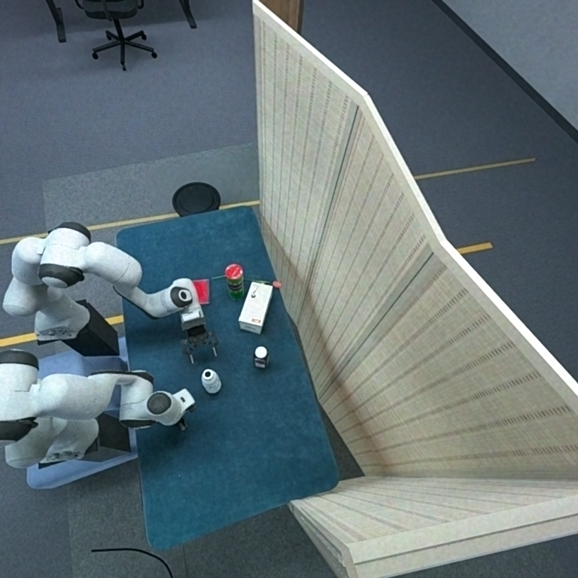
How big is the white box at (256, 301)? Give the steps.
True span ~ 21.9 cm
Edge pixels: (248, 330), (262, 284)
Apparent span = sqrt((262 - 248)**2 + (330 - 284)**2) = 48 px
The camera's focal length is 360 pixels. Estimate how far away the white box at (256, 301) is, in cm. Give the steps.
Distance from the camera = focal length * true span / apparent span = 360 * 21.9 / 48 = 164.2 cm
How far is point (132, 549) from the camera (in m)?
1.82
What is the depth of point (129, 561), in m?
1.81
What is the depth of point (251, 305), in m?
1.60
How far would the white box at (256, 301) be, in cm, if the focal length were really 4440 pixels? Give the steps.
Distance from the camera = focal length * true span / apparent span = 4440 * 21.9 / 48 = 2025.8 cm
